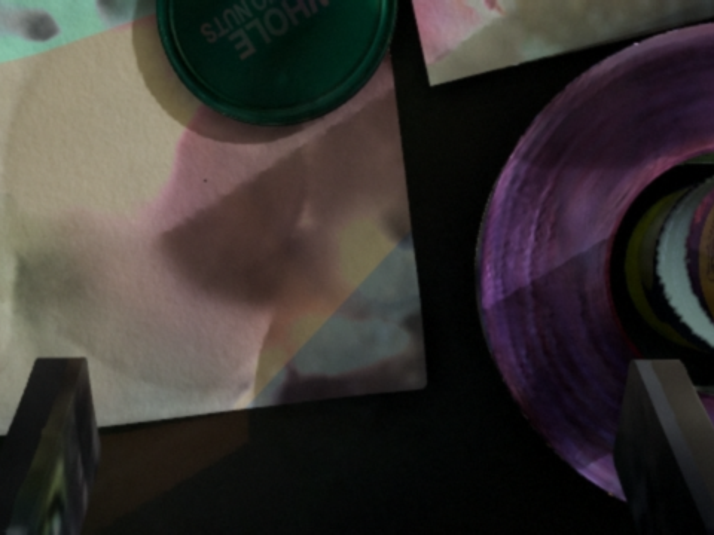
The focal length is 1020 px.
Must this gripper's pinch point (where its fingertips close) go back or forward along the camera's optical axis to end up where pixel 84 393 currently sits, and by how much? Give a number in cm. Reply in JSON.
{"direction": "back", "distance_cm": 1.9}

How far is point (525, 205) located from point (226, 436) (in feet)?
0.459

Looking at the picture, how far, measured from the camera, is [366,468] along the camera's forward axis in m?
0.369

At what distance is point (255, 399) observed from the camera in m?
0.372

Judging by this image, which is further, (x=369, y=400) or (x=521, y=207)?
(x=369, y=400)

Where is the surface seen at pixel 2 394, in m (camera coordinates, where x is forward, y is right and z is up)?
(0.371, -0.130, -0.047)

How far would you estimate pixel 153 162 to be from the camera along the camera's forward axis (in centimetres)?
37.6

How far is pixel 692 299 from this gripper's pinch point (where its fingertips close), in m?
0.126

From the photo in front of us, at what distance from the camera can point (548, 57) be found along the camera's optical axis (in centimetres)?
36.3

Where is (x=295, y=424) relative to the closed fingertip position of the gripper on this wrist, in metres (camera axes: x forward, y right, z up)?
(0.199, -0.022, -0.042)

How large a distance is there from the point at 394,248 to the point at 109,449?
12.9cm

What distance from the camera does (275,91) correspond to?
0.367 metres

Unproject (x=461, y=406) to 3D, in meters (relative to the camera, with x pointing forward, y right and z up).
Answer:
(0.366, 0.037, -0.050)

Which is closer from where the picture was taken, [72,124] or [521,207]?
[521,207]

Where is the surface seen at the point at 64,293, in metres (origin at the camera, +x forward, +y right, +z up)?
(0.379, -0.109, -0.010)

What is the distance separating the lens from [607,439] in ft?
1.037

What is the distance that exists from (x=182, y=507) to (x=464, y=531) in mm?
103

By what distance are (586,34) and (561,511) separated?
167 mm

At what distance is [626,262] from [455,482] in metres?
0.098

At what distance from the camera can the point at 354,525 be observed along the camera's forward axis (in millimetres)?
369

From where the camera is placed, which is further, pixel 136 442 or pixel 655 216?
pixel 136 442

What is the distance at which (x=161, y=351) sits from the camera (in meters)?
0.375

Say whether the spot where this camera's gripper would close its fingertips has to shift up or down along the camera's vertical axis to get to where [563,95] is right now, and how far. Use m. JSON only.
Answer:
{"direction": "up", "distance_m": 0.068}

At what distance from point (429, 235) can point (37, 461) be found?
24.6 centimetres

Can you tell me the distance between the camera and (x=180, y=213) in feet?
1.231
